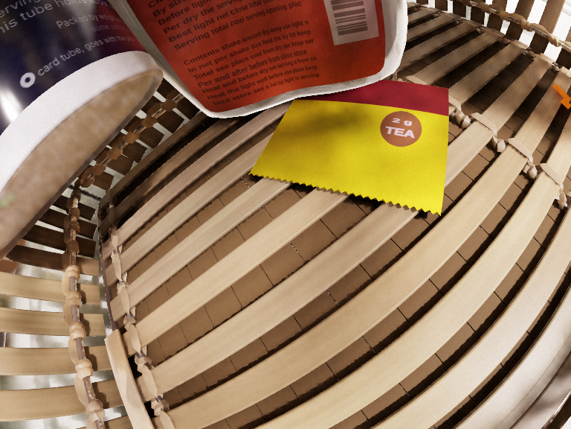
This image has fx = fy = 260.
**Question:** Is distance camera to the yellow sachet at (357, 144) smaller than 0.04m?
[A] No [B] Yes
**Answer:** [A] No

**Question:** What's the distance to the spot at pixel (358, 171) from the camera position?
[A] 0.040m [B] 0.066m
**Answer:** [B] 0.066m

**Question:** farther from camera: the spot at pixel (297, 56) than the spot at pixel (477, 320)?
[A] Yes [B] No
**Answer:** [A] Yes

**Question:** Is the spot at pixel (255, 126) nearer the camera than the spot at pixel (210, 310) is?
[A] No [B] Yes
**Answer:** [A] No

**Question:** Is the spot at pixel (397, 304) nearer the camera than the spot at pixel (166, 262) is?
[A] Yes [B] No
**Answer:** [A] Yes

**Question:** Measure how far the spot at pixel (255, 126) and the spot at pixel (477, 320) are from each other.
[A] 0.089m [B] 0.140m [C] 0.221m
**Answer:** [A] 0.089m

